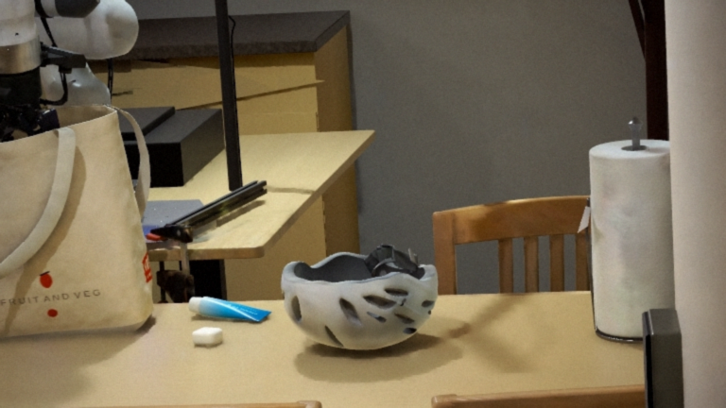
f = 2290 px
The white case at column 199, row 337 appears at a camera distance of 355 centimeters.
From where the picture was taken, the bicycle helmet at column 333, row 295 is about 336 centimeters away.
The estimated depth of the point at column 99, row 343 from the camera is 361 centimeters.
